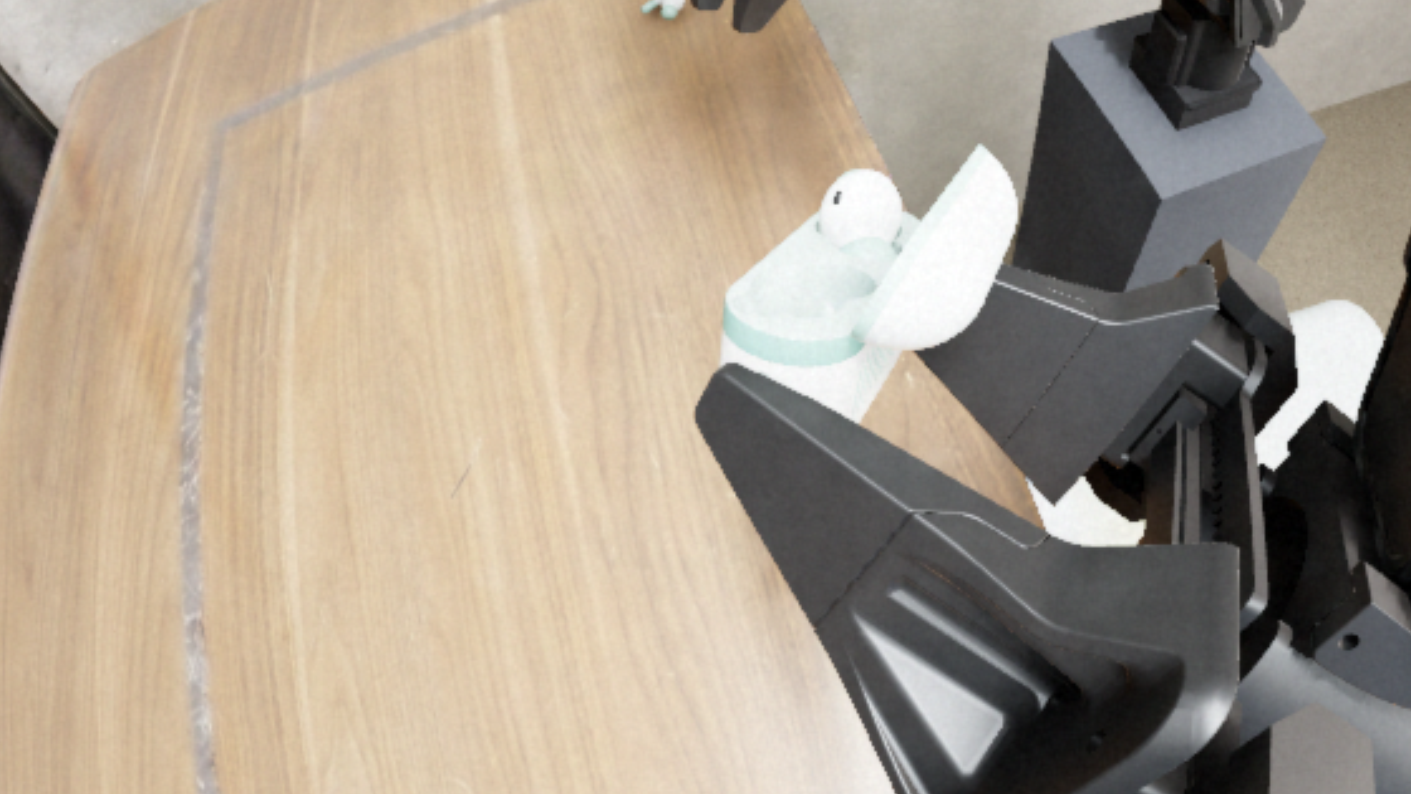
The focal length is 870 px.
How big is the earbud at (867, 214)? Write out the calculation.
Real size ≈ 1.5 cm
Edges: (821, 208), (901, 219)
Size in the image = sqrt((901 - 821)^2 + (219 - 208)^2) = 81 px
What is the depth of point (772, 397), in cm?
11.6
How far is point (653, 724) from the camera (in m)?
0.367
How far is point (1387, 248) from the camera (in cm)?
123.4
